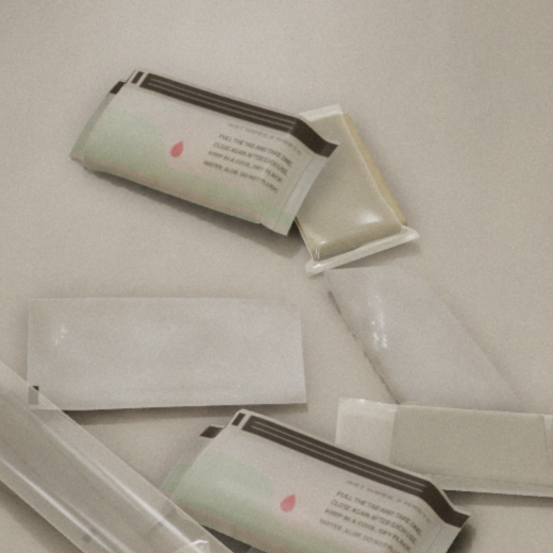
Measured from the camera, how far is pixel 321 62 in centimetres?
101.1

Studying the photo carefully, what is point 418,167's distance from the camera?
973 mm

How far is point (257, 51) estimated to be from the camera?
101.6 centimetres

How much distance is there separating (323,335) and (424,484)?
85 mm

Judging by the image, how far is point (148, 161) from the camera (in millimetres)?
961

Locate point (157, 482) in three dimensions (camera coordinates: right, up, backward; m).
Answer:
(-0.039, -0.067, -0.882)

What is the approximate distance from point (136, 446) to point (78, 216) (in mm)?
107

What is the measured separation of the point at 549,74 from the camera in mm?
1003

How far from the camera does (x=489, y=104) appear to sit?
0.993m

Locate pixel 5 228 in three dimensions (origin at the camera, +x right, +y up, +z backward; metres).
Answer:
(-0.096, 0.017, -0.959)

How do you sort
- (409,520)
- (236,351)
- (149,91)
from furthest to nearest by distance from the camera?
(149,91)
(236,351)
(409,520)

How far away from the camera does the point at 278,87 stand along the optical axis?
1002 mm

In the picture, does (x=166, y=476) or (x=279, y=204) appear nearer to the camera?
(x=166, y=476)

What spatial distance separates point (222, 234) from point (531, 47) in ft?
0.483

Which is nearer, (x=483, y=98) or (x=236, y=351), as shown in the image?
(x=236, y=351)

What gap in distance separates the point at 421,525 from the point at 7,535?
0.134m

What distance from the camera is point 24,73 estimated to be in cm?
101.1

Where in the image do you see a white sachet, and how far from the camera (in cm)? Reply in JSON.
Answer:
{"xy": [181, 363], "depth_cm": 90.6}
